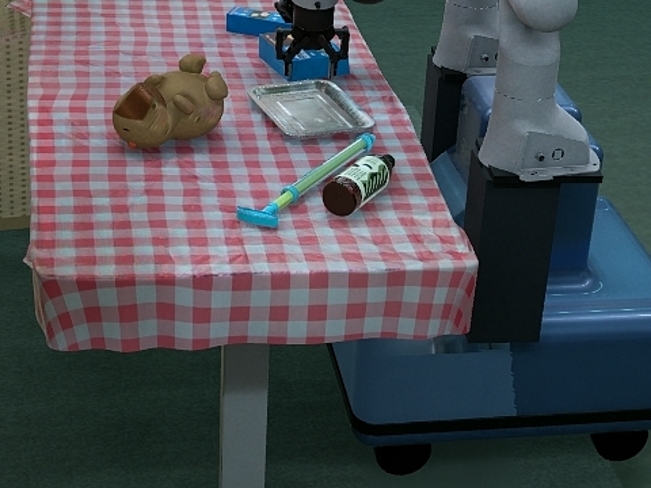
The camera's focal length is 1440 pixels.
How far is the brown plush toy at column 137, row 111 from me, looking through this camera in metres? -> 2.57 meters.
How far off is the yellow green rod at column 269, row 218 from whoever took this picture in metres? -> I'd estimate 2.36 meters.
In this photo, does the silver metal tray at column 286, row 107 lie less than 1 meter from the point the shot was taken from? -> No.
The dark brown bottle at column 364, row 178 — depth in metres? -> Depth: 2.43 meters.
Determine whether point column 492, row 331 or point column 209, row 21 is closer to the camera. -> Point column 492, row 331 sits closer.
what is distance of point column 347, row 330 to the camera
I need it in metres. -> Its depth is about 2.32 meters.
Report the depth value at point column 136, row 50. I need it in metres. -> Looks like 3.07 meters.
